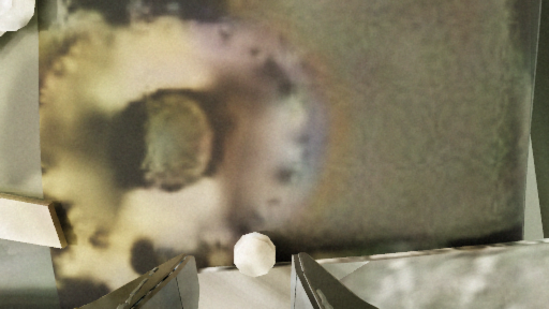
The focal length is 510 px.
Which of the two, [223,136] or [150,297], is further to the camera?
[223,136]

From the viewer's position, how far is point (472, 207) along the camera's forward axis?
0.408 ft

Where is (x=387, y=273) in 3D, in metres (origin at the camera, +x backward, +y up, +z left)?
(-0.121, -0.028, -0.027)

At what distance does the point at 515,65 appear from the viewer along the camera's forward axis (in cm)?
12.1

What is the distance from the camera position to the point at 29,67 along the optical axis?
11.4cm

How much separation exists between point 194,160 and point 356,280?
0.048m

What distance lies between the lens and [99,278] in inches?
4.84

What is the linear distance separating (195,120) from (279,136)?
0.020 meters

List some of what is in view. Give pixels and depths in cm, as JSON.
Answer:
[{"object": "small off-white disc", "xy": [254, 263], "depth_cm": 11.8}, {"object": "flat whitish strip", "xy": [45, 231], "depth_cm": 11.7}]

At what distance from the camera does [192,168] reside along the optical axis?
0.119 meters

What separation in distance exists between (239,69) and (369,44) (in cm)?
3.0

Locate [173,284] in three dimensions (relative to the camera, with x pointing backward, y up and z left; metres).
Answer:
(-0.079, -0.020, 0.016)

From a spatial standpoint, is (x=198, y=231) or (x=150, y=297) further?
(x=198, y=231)

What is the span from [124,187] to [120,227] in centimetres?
1.0

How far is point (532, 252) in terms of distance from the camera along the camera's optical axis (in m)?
0.121

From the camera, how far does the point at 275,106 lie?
4.63 inches

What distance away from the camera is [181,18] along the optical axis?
112 mm
